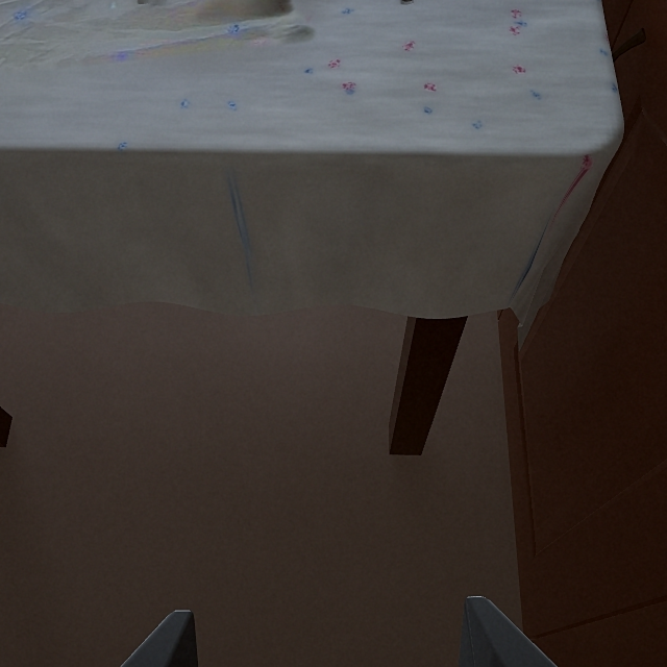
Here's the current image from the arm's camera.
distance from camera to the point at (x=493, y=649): 8.8 centimetres
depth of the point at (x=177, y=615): 10.4 centimetres
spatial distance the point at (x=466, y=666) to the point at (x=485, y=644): 1.5 centimetres
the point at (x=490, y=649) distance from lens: 8.9 centimetres
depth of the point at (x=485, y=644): 9.2 centimetres
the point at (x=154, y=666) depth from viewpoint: 8.9 centimetres
